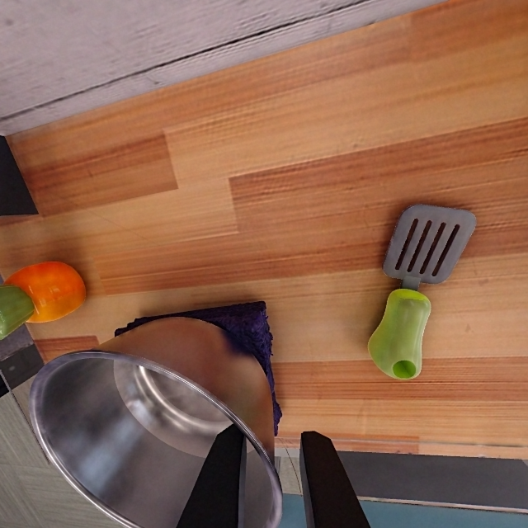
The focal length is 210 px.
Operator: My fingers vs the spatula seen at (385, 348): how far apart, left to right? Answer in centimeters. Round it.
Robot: Probably 6cm right.
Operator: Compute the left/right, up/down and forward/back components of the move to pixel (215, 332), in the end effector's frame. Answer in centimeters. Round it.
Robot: It's 3cm left, 4cm up and 2cm forward.
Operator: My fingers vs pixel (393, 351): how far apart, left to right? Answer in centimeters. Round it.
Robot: Probably 6cm right.
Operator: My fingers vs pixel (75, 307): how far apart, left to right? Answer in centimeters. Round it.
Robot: Probably 13cm left.
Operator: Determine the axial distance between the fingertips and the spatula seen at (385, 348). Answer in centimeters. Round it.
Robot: Around 2cm to go.
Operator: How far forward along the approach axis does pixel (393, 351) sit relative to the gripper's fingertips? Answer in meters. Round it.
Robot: About 0.02m along the axis.
